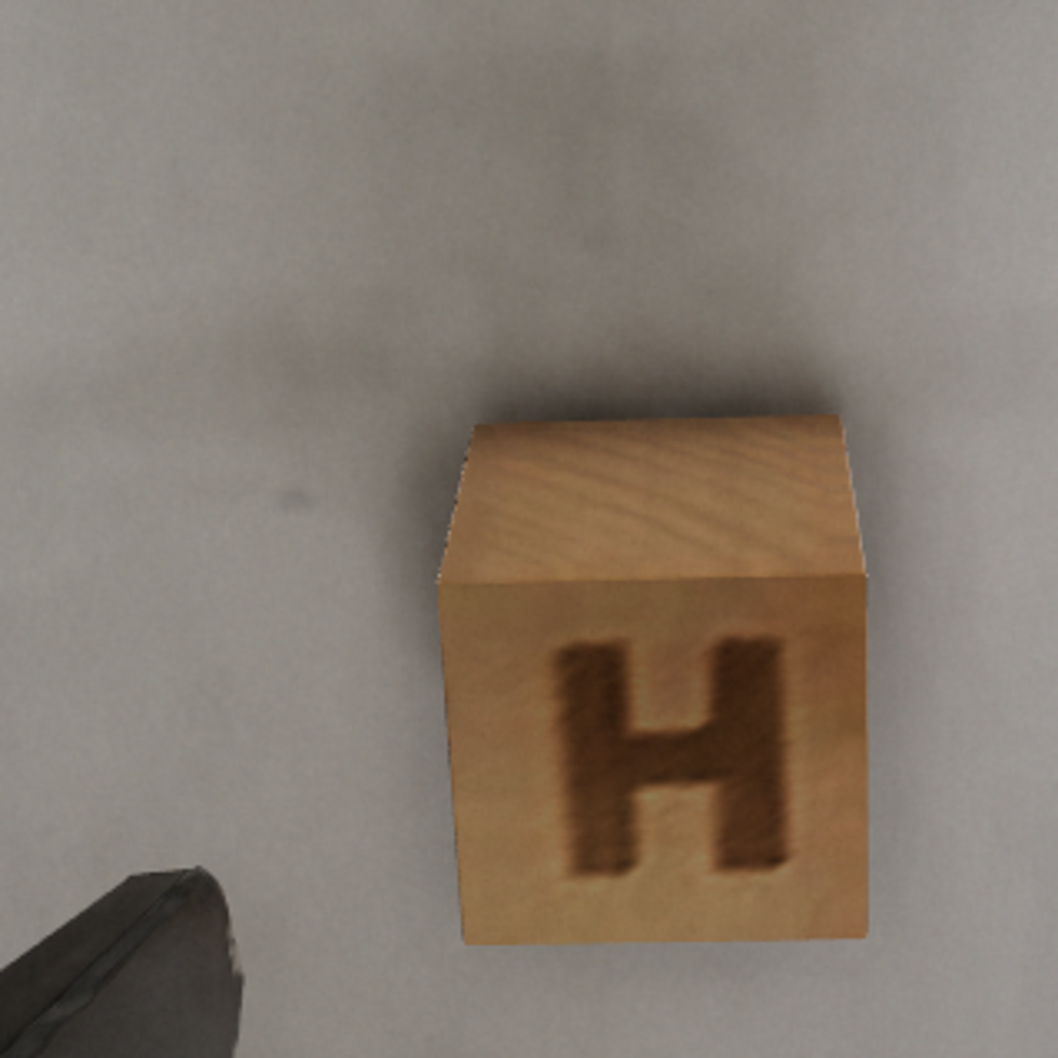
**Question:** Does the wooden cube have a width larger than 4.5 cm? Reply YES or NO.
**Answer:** NO

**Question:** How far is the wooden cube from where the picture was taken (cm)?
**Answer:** The camera's distance to the wooden cube comes out to 16.7 cm.

